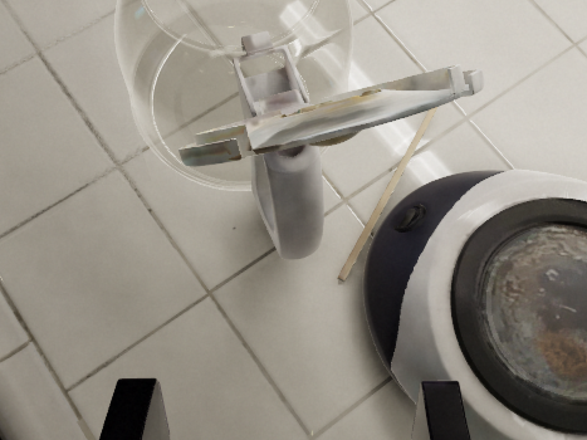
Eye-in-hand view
### Which is in closer range of the fingertips, the wooden chopstick at pixel x=387, y=192 or the clear glass carafe at pixel x=241, y=111?
clear glass carafe

### State whether the point at x=258, y=181 appears left or right of the gripper.
left

### depth of the point at x=585, y=323
Use mm. Digits only.
371

### gripper has to go left to reach the point at x=585, y=323?
No.

